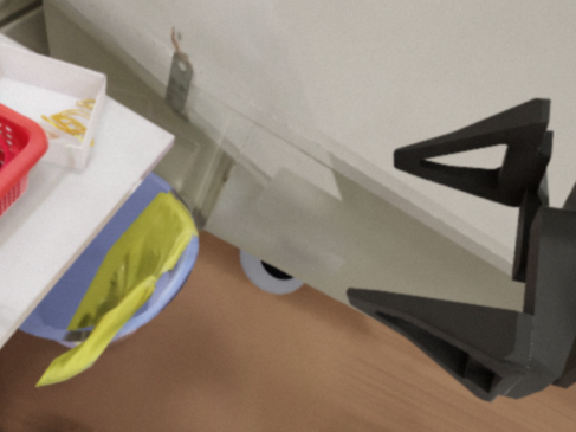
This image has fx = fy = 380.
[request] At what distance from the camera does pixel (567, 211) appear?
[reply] Approx. 14.9cm.
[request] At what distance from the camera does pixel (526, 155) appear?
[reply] Approx. 19.1cm.
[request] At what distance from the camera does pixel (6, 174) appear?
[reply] Approx. 25.3cm.
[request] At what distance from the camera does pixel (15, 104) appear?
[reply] Approx. 35.7cm.
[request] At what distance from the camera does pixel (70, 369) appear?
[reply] Approx. 52.4cm.
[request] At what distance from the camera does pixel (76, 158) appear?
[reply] Approx. 33.7cm.
